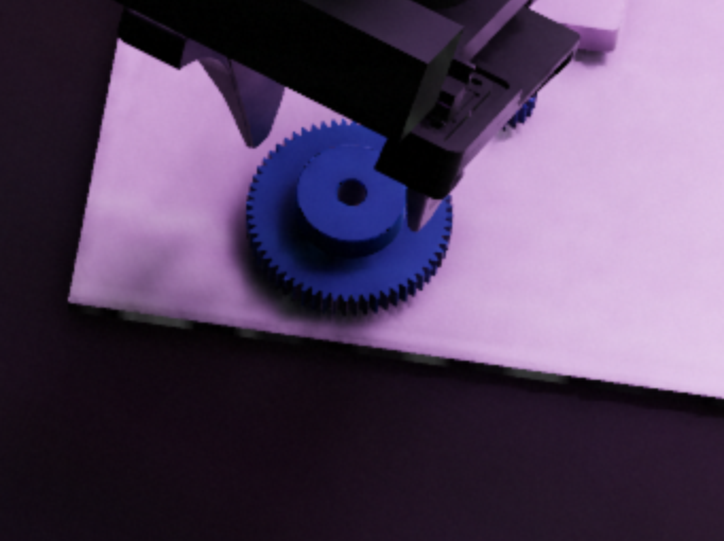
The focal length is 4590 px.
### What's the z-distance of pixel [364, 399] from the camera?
1.37 m

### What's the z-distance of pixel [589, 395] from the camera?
1.37 m

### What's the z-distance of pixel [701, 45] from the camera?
1.42 m

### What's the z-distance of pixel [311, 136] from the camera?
1.39 m

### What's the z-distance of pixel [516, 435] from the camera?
1.36 m

